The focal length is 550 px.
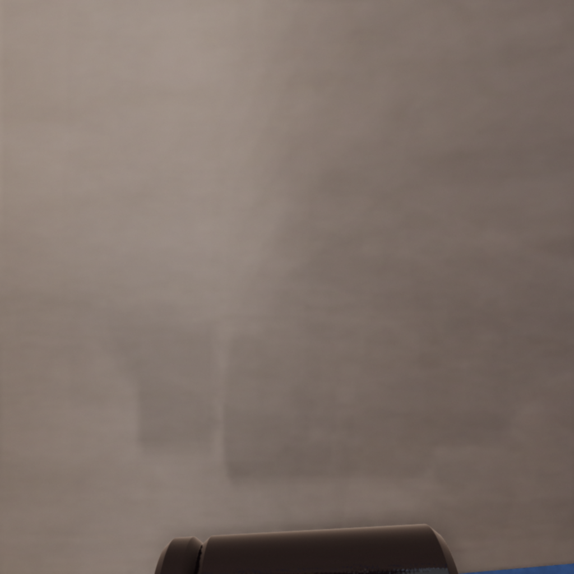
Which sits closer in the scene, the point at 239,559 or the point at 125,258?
the point at 239,559

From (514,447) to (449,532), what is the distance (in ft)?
0.074

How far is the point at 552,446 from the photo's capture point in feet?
0.375

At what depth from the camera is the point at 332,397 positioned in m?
0.115

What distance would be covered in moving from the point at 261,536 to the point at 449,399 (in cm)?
5.2

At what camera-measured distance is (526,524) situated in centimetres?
11.5

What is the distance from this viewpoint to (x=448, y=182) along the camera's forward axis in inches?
4.42

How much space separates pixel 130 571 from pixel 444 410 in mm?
76

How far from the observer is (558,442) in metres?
0.114

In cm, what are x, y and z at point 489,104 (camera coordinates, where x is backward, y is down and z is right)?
(-11.1, -3.7, 4.1)

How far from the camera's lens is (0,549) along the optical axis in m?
0.119

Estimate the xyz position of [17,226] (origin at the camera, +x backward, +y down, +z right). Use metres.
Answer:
(-0.115, -0.013, -0.057)

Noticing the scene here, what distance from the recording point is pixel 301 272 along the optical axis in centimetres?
11.4

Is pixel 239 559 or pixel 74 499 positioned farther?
pixel 74 499

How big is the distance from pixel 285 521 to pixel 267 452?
0.015m

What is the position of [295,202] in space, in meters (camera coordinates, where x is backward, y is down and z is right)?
(-0.113, -0.018, 0.002)

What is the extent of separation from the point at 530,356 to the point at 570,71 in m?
0.058

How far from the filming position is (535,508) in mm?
115

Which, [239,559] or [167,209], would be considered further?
[167,209]

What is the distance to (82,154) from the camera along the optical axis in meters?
0.114

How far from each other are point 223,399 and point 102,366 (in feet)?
0.087
